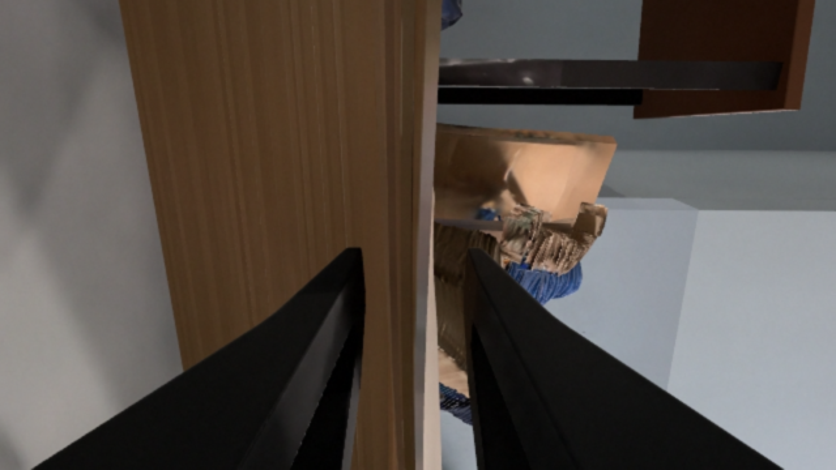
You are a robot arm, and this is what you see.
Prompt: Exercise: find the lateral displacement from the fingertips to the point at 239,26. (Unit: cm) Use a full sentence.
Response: Lining my fingers up with the point at 239,26 takes a sideways move of 4.0 centimeters to the left.

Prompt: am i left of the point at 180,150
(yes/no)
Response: no

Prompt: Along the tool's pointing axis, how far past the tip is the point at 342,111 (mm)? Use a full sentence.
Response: The forward offset of the point at 342,111 from the gripper's fingertips along the gripper's pointing direction is 22 millimeters.

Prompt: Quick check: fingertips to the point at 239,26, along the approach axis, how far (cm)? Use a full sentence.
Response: The fingertips would come level with the point at 239,26 after a forward move of 4.4 centimeters.

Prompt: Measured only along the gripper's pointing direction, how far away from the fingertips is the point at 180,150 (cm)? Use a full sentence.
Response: Along the gripper's pointing direction, the point at 180,150 lies ahead of the fingertips by 4.3 centimeters.

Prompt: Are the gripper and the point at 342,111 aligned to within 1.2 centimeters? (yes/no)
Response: no

